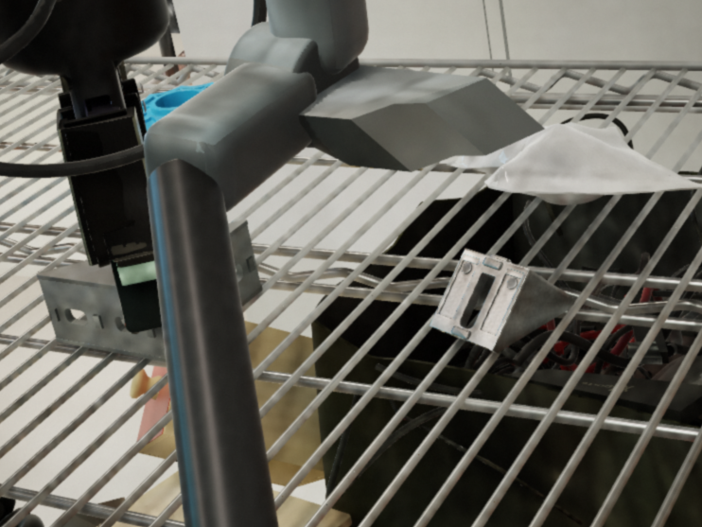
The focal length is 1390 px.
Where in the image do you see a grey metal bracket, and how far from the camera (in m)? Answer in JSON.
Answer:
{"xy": [527, 303], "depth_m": 0.599}

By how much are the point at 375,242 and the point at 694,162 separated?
45.6 centimetres

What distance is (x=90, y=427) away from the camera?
196.6 centimetres

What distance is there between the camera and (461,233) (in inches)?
38.07

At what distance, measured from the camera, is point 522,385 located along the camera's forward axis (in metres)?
0.57

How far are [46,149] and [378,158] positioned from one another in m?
0.68

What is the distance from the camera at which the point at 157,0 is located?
577mm

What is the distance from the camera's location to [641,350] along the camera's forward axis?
1.890ft

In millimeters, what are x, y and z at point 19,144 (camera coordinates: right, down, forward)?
(-229, -82, 958)

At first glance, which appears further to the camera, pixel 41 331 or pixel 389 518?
pixel 41 331

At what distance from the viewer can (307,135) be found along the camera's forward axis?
1.063 feet

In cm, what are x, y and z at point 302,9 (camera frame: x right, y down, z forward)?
(-1.1, -5.9, 32.1)

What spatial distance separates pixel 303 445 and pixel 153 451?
128 mm

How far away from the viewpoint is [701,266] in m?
0.90

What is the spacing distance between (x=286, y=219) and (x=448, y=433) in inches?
45.99

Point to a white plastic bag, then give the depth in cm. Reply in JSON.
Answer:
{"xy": [605, 165], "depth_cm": 65.8}

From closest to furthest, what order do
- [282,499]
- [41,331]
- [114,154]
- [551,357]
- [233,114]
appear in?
1. [233,114]
2. [114,154]
3. [282,499]
4. [551,357]
5. [41,331]

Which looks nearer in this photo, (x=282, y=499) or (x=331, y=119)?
(x=331, y=119)

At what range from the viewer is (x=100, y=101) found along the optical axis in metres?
0.57
